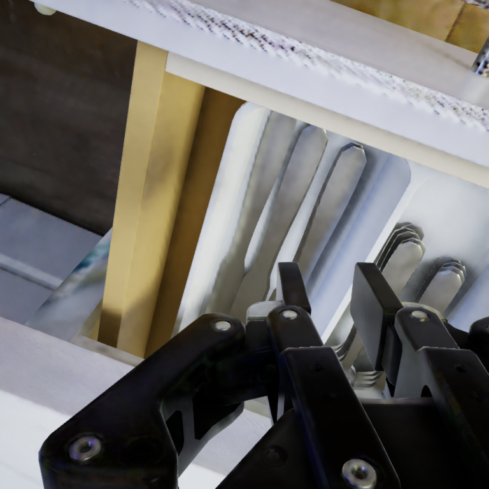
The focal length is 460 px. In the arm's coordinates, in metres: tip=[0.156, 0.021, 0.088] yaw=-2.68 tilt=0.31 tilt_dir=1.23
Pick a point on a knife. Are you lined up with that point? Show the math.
Knife: pixel (300, 183)
Spot straight below the gripper: (340, 155)
Offset right in the image ≈ -0.023 m
Offset up in the image ≈ -0.022 m
Image right, in the arm's axes = (cos(yaw), sin(yaw)) = (cos(-2.68), sin(-2.68)) = (-0.895, -0.445)
Image up, in the arm's axes = (-sin(yaw), cos(yaw)) = (0.445, -0.895)
Move = offset right × image right + offset up × image up = -0.023 × (-0.895, -0.445) + (-0.022) × (0.445, -0.895) = (0.011, 0.030) m
Goal = tip + move = (0.156, 0.021) + (0.011, 0.030) = (0.167, 0.051) m
Length of the move = √(0.011² + 0.030²) = 0.032 m
Lined up (within 0.02 m)? 0.032 ≥ 0.02, so no
